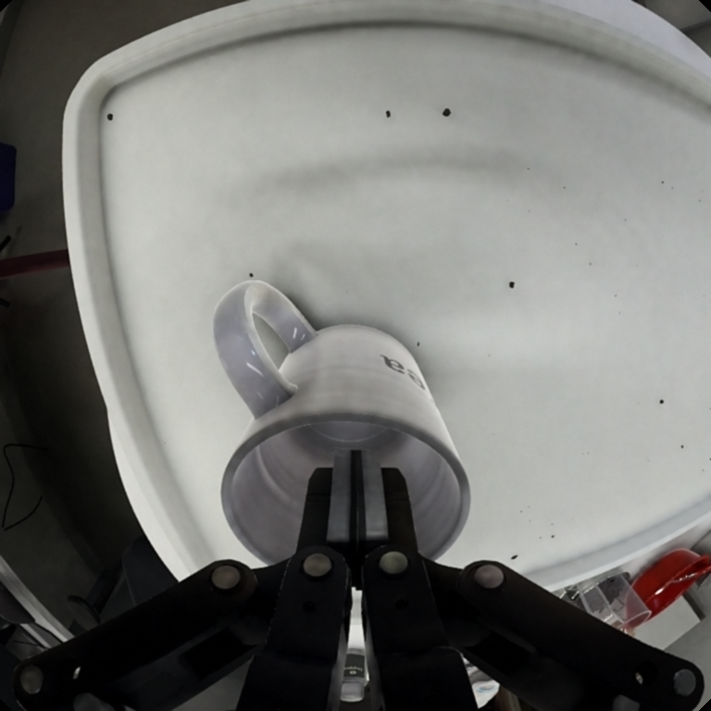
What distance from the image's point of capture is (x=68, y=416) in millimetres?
1030

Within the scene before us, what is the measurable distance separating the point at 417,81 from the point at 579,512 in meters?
0.33

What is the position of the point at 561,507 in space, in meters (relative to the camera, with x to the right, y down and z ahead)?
(0.168, 0.125, 0.224)

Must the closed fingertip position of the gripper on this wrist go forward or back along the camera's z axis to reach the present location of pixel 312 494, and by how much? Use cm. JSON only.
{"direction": "back", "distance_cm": 1.8}

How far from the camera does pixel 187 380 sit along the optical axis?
0.19m

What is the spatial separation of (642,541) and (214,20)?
1.783ft

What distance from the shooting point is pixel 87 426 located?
1.04 metres

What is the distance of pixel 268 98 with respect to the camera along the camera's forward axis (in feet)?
0.45

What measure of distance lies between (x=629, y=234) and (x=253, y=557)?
364 mm

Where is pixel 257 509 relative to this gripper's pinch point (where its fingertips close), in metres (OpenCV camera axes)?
(-0.038, 0.022, 0.017)

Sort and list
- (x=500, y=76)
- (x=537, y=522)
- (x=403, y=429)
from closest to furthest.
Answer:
(x=403, y=429), (x=500, y=76), (x=537, y=522)

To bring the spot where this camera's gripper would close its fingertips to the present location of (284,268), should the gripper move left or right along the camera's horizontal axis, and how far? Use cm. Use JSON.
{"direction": "left", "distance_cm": 3.6}

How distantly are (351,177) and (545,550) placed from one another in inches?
13.06

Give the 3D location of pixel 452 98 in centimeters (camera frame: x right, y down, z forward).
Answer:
(5.0, -13.2, 13.6)

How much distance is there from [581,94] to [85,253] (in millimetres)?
300

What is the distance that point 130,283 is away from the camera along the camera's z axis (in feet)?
0.55

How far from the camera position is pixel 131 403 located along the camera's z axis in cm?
17.7

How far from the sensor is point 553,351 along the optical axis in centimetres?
18.1

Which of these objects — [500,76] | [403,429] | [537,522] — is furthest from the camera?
[537,522]

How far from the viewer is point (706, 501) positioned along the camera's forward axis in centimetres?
23.5

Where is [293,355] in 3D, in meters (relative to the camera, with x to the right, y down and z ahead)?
(-0.028, 0.000, 0.152)

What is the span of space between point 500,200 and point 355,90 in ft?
0.31

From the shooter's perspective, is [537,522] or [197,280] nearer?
[197,280]

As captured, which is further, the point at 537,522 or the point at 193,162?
the point at 537,522

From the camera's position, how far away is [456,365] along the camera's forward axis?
7.22 inches

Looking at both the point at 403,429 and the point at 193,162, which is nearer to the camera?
the point at 403,429

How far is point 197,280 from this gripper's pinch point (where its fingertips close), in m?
0.13
